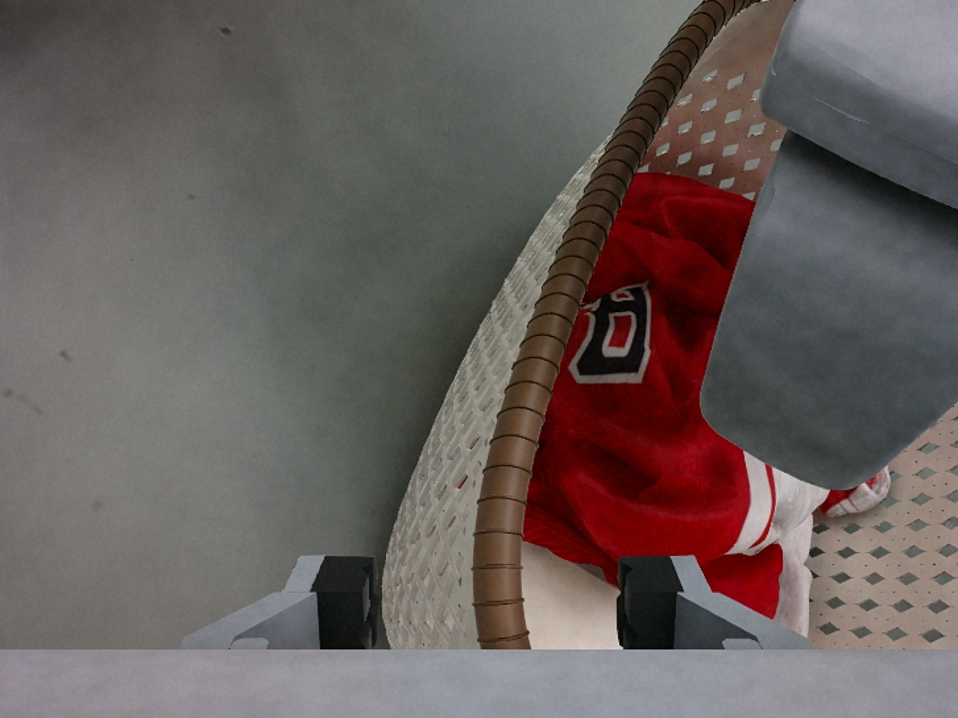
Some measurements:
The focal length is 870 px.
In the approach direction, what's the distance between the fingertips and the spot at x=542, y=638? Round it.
Roughly 16 cm.

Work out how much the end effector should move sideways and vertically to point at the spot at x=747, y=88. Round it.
10 cm to the right and 11 cm up.

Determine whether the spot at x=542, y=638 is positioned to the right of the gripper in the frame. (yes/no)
Yes

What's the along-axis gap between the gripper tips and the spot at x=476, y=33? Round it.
29 cm.

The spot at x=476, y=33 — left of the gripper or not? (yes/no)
Yes

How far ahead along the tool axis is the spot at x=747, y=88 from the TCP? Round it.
Around 21 cm forward.

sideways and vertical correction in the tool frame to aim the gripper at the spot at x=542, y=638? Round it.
In the end effector's frame, pointing the fingers straight at the spot at x=542, y=638 calls for a shift of 2 cm to the right and 11 cm down.

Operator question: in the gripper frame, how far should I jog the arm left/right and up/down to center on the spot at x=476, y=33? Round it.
The gripper should go 1 cm to the left and 14 cm up.

